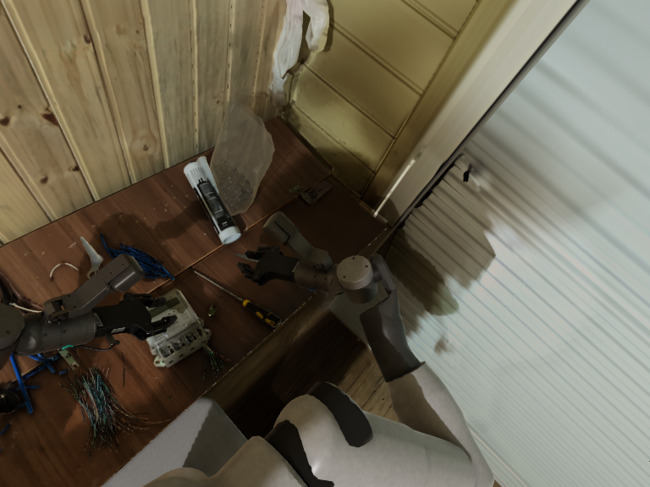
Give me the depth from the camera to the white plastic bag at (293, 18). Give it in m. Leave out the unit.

0.784

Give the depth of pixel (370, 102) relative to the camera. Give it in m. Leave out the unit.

0.957

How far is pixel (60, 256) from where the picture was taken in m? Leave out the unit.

0.749

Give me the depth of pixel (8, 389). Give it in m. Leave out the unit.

0.636

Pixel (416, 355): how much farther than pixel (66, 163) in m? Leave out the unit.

0.767

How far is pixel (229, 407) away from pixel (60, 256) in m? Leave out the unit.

0.909

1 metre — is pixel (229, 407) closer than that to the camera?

no

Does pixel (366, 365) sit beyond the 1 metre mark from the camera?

yes

